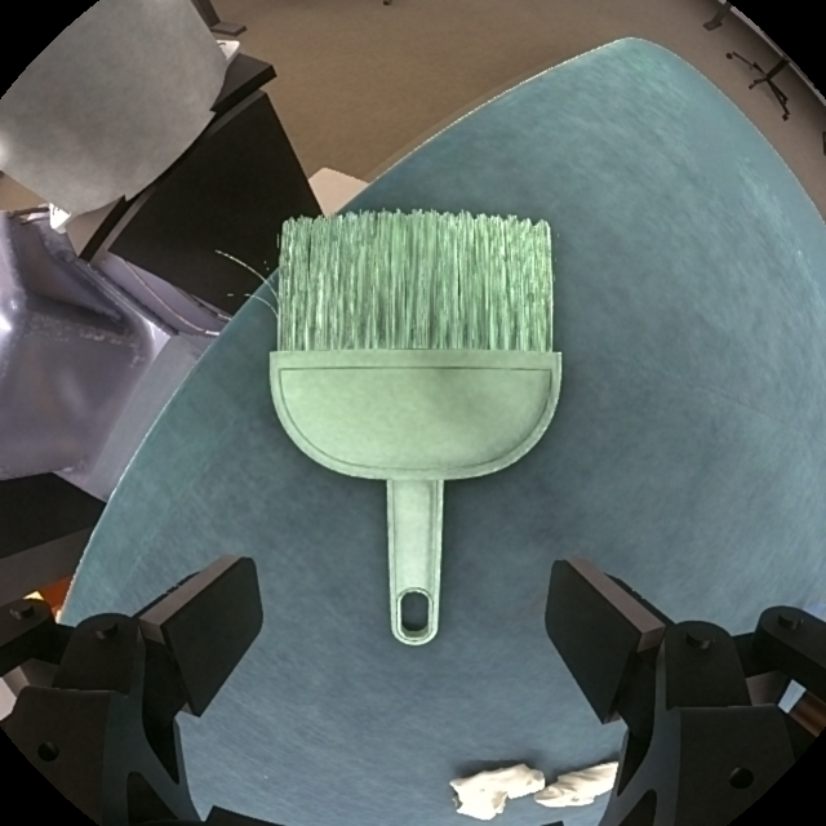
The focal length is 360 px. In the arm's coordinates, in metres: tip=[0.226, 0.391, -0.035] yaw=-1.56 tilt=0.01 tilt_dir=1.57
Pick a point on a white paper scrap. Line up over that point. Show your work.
White paper scrap: at (491, 800)
Going straight down, the gripper lands at: (407, 525)
Error right in the picture ≈ 0.052 m
Error up in the picture ≈ -0.204 m
Picture right, in the arm's axes = (cos(yaw), sin(yaw)) = (cos(-1.56), sin(-1.56)) = (0.011, -1.000)
Picture up, in the arm's axes = (-sin(yaw), cos(yaw)) = (1.000, 0.011)
Move = error right × picture right + error up × picture up = 0.052 × (0.011, -1.000) + (-0.204) × (1.000, 0.011) = (-0.203, -0.054) m
New position = tip + move = (0.226, 0.391) + (-0.203, -0.054) = (0.023, 0.337) m
Distance to move = √((-0.203)² + (-0.054)²) = 0.210 m
Lined up to begin with (within 0.02 m)? 0.210 ≥ 0.02, so no
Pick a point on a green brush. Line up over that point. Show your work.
Green brush: at (482, 399)
Going straight down, the gripper lands at: (407, 525)
Error right in the picture ≈ 0.029 m
Error up in the picture ≈ 0.051 m
Picture right, in the arm's axes = (cos(yaw), sin(yaw)) = (cos(-1.56), sin(-1.56)) = (0.011, -1.000)
Picture up, in the arm's axes = (-sin(yaw), cos(yaw)) = (1.000, 0.011)
Move = error right × picture right + error up × picture up = 0.029 × (0.011, -1.000) + 0.051 × (1.000, 0.011) = (0.051, -0.028) m
New position = tip + move = (0.226, 0.391) + (0.051, -0.028) = (0.277, 0.363) m
Distance to move = √(0.051² + (-0.028)²) = 0.058 m
Lined up to begin with (within 0.02 m)? 0.058 ≥ 0.02, so no
